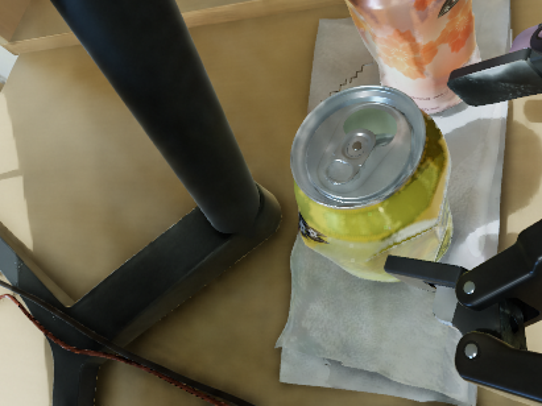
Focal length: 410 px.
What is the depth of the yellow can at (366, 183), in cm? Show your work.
True span ~ 5.9 cm
Endpoints: (294, 185), (448, 181)
Apparent span = sqrt((448 - 294)**2 + (185 - 181)**2) = 154 px
Distance from the camera = focal length * true span / apparent span = 410 * 5.9 / 154 = 15.7 cm
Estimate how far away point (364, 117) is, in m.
0.189
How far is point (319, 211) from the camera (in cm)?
16.1
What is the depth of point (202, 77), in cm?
18.1
